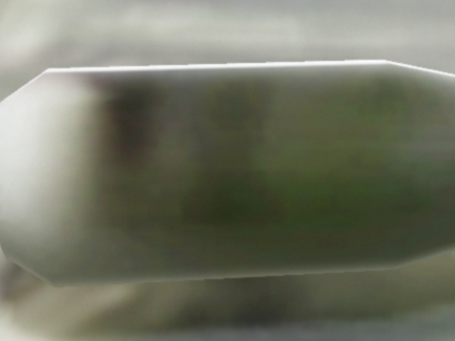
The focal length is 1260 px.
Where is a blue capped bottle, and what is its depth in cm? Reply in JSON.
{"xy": [266, 146], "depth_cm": 22.5}
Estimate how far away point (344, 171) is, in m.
0.226
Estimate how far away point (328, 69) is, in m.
0.237
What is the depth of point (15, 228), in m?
0.223
